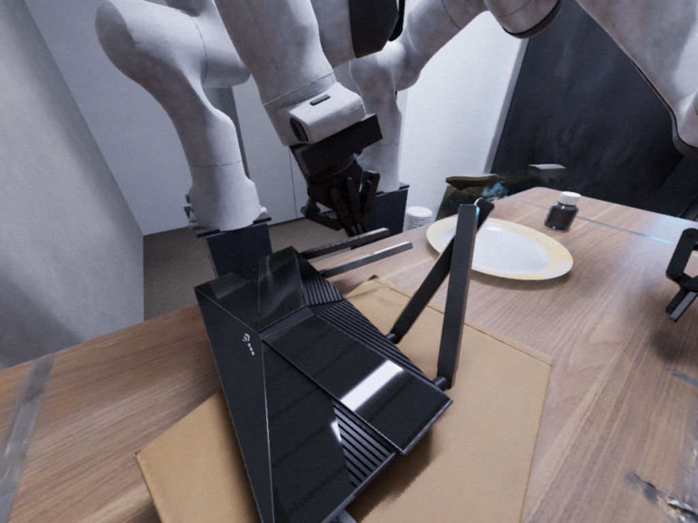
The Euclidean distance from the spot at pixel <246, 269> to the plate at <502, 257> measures 463 mm.
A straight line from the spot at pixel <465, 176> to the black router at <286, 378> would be 1839 mm long.
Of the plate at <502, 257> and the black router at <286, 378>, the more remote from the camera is the plate.
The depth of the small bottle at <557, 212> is 597 mm.
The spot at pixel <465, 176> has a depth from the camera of 1706 mm.
